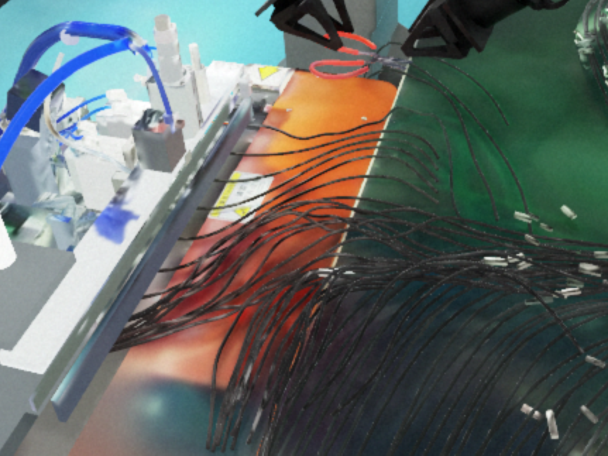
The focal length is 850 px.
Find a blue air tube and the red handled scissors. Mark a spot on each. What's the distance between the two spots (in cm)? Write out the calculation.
Blue air tube: pixel (61, 76), depth ≈ 84.5 cm
Red handled scissors: pixel (390, 61), depth ≈ 100.4 cm
Offset across the image ≈ 34.0 cm
Depth offset = 100.4 - 84.5 = 15.9 cm
Straight-line distance = √(offset across the image² + depth offset²) = √(34.0² + 15.9²) = 37.5 cm
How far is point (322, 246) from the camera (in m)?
0.883
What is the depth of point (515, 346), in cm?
75.2
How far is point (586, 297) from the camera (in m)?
0.799
